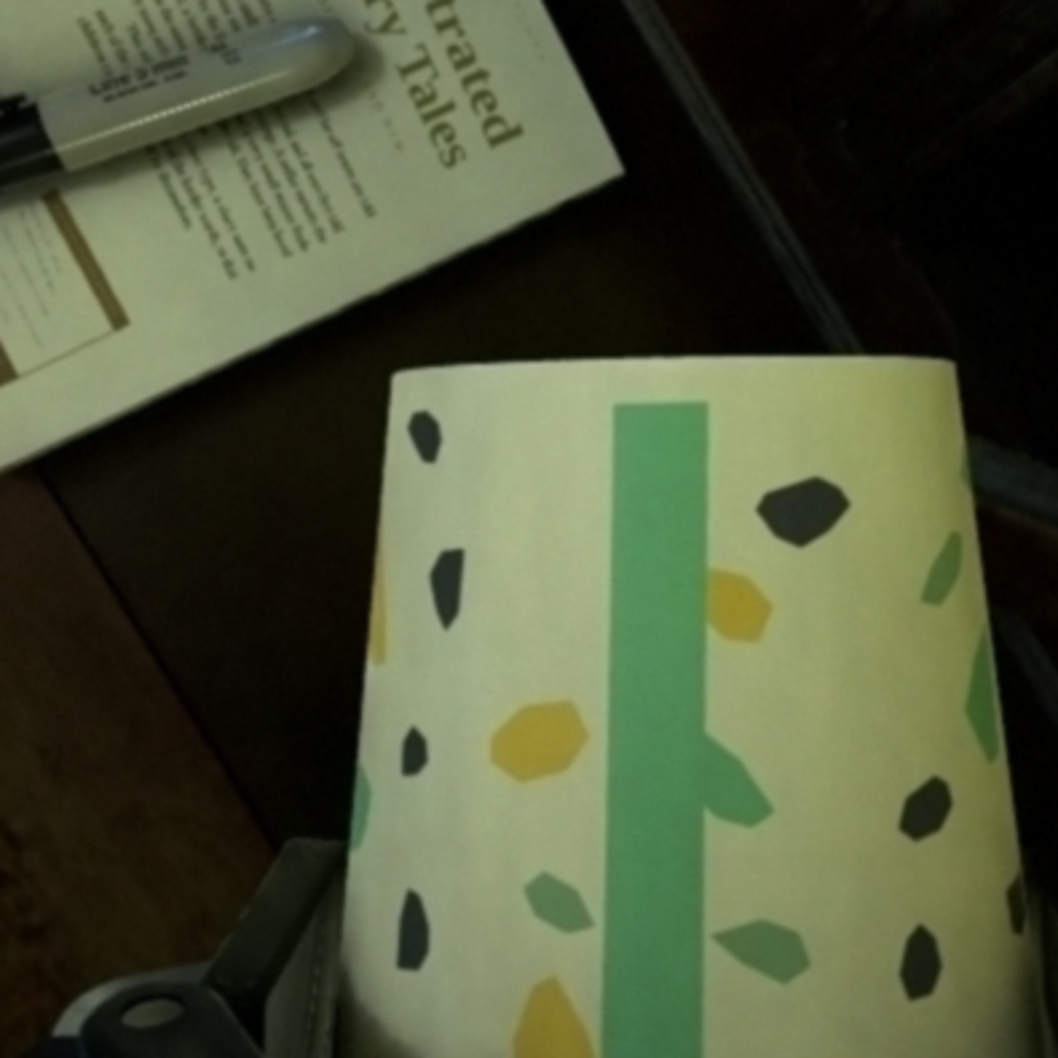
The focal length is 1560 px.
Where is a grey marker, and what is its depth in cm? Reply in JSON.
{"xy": [129, 105], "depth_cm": 42.0}
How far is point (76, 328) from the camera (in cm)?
43.3
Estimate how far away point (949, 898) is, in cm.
14.1
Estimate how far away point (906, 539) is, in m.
0.143
